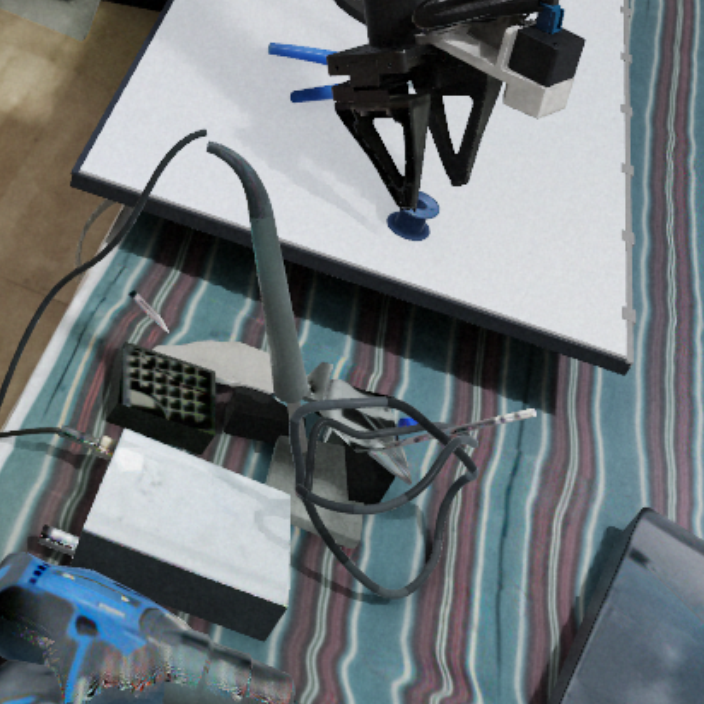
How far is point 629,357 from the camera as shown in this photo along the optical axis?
0.93m

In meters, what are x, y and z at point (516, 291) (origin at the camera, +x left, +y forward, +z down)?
(-0.105, 0.951, -0.039)

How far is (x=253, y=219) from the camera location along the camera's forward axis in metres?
0.74

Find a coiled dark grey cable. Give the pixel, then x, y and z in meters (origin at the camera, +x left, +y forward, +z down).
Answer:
(306, 499), at (0.024, 0.747, 0.076)

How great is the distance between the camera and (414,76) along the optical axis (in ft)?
2.94

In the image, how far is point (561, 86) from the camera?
85.4cm

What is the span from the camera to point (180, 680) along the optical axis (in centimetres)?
68.7

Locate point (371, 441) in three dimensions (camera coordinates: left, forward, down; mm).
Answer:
(-11, 832, 51)

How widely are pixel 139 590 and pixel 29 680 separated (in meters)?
0.11

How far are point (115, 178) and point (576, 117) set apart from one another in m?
0.41

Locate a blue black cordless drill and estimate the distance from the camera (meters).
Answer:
(110, 636), 0.680 meters

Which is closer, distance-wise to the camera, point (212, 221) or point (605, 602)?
point (605, 602)

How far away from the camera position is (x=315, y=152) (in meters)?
1.00

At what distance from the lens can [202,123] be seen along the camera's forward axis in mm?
986

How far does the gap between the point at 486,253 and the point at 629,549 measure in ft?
0.71

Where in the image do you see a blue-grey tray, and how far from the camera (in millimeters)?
[684,687], 819 millimeters

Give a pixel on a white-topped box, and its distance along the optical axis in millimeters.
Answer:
(166,549), 745 millimeters

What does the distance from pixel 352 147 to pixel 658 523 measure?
1.084 feet

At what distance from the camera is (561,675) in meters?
0.83
